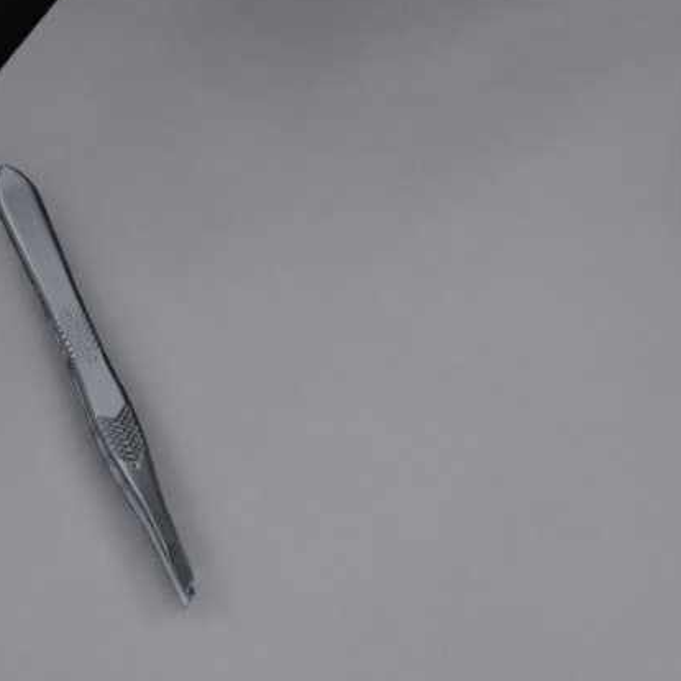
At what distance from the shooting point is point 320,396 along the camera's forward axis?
2.225ft

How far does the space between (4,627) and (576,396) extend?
10.6cm

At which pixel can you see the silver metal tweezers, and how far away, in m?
[137, 475], 0.661 m

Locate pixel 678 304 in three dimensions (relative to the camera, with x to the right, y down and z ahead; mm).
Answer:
(59, -6, 689)

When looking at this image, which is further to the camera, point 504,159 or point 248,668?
point 504,159

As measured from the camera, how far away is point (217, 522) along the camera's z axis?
668 millimetres

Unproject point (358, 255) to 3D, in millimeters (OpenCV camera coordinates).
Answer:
(3, -15, 690)

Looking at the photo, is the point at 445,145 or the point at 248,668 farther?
the point at 445,145

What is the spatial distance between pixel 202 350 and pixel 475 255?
51 mm

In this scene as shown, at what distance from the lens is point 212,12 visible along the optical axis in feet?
2.325

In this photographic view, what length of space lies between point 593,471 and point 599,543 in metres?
0.013

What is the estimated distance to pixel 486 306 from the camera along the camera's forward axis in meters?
0.687

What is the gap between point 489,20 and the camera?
2.332 feet

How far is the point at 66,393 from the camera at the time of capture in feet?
2.219

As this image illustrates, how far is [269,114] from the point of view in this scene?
701 mm

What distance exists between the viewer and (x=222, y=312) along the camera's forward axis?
2.244 ft

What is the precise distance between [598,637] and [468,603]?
0.022m
